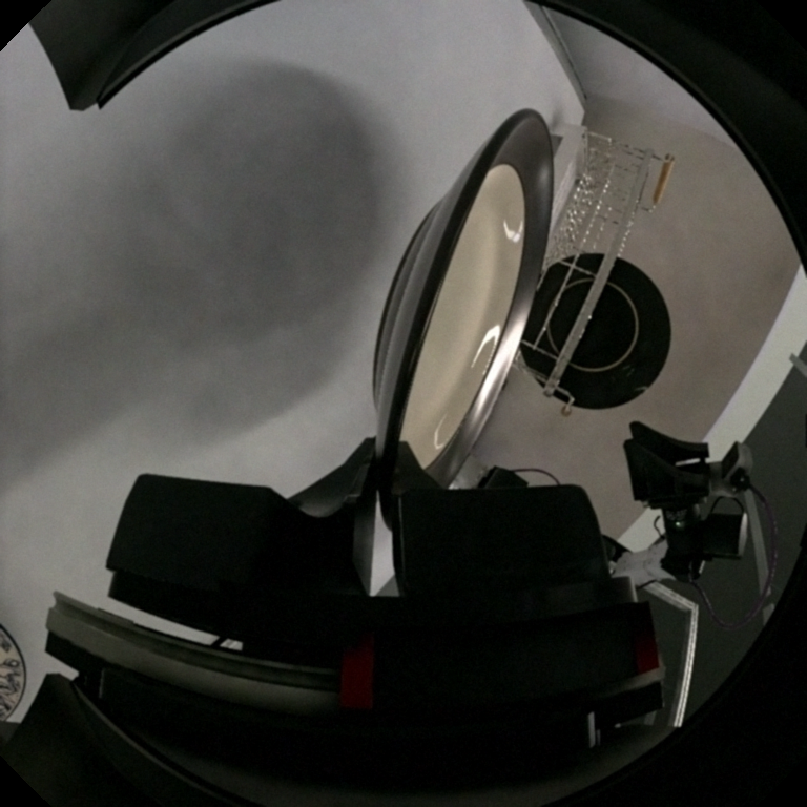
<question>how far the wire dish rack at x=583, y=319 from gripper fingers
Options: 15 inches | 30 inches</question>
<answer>15 inches</answer>
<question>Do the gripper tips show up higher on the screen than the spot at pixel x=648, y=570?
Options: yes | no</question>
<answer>yes</answer>
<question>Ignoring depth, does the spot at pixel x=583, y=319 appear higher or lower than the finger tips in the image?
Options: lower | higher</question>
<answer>higher</answer>
